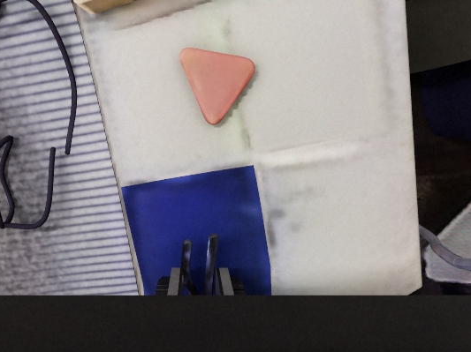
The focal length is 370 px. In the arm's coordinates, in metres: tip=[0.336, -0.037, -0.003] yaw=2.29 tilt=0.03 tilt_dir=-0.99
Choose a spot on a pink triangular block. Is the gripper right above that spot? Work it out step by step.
Pink triangular block: at (208, 82)
Where the gripper would land: (200, 268)
Gap right in the image ≈ 0.004 m
Gap up in the image ≈ 0.114 m
Image right, in the arm's axes = (cos(yaw), sin(yaw)) = (cos(2.29), sin(2.29)) = (-0.659, 0.752)
Image up, in the arm's axes = (-sin(yaw), cos(yaw)) = (-0.752, -0.659)
Move = gap right × image right + gap up × image up = 0.004 × (-0.659, 0.752) + 0.114 × (-0.752, -0.659) = (-0.088, -0.072) m
Target = tip + move = (0.336, -0.037) + (-0.088, -0.072) = (0.248, -0.109) m
Length of the move = √((-0.088)² + (-0.072)²) = 0.114 m
Lined up (within 0.02 m)? 0.114 ≥ 0.02, so no
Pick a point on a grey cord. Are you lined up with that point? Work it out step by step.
Grey cord: at (433, 239)
Where the gripper would land: (200, 268)
Gap right in the image ≈ 0.151 m
Gap up in the image ≈ 0.016 m
Image right, in the arm's axes = (cos(yaw), sin(yaw)) = (cos(2.29), sin(2.29)) = (-0.659, 0.752)
Image up, in the arm's axes = (-sin(yaw), cos(yaw)) = (-0.752, -0.659)
Move = gap right × image right + gap up × image up = 0.151 × (-0.659, 0.752) + 0.016 × (-0.752, -0.659) = (-0.112, 0.103) m
Target = tip + move = (0.336, -0.037) + (-0.112, 0.103) = (0.224, 0.066) m
Length of the move = √((-0.112)² + 0.103²) = 0.152 m
Lined up (within 0.02 m)? 0.152 ≥ 0.02, so no
